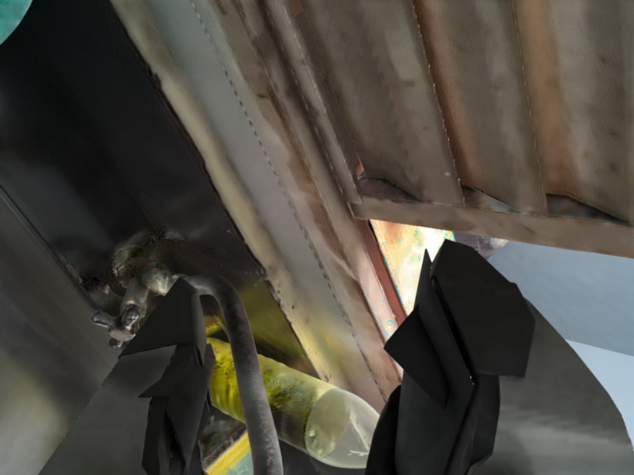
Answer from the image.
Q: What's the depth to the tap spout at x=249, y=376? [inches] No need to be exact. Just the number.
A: 12
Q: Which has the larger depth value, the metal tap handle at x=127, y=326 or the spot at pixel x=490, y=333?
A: metal tap handle at x=127, y=326
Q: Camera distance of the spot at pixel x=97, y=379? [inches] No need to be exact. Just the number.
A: 23
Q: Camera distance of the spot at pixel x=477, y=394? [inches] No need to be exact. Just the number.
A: 3
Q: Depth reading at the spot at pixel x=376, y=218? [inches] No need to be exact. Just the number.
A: 14
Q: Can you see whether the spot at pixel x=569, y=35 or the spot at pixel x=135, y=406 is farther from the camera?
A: spot at pixel x=569, y=35
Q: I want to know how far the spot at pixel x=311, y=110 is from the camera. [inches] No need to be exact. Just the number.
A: 13
